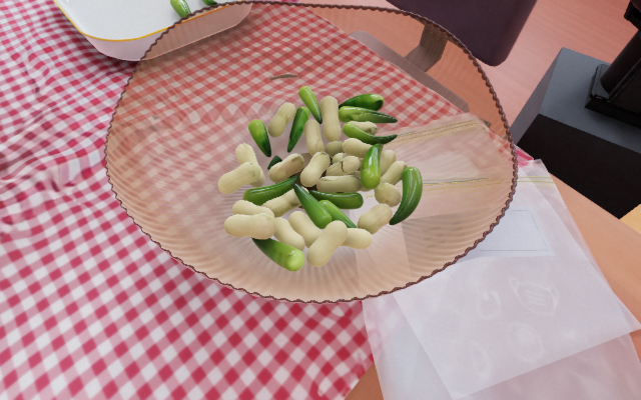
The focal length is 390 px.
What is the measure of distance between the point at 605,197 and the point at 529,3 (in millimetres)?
478

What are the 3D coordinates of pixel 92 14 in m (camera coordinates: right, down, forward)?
(-0.257, -0.210, 0.441)

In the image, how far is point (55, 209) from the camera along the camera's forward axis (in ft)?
1.012

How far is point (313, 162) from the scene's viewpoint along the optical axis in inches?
12.72

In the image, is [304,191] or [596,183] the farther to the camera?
[596,183]

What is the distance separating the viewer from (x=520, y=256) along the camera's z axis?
296mm

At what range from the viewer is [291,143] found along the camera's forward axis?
343 mm

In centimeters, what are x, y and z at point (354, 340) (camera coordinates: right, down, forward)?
(2.3, 9.5, 26.4)

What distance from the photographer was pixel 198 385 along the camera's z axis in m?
0.244

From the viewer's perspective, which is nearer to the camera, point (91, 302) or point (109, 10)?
point (91, 302)

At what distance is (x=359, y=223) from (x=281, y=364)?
109mm

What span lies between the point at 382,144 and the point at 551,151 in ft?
0.731

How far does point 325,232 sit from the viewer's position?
26.7 centimetres

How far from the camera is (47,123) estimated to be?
0.345m

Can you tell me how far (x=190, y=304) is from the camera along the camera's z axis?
0.272 m

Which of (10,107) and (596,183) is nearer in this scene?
(10,107)

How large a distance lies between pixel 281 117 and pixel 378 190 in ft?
0.368
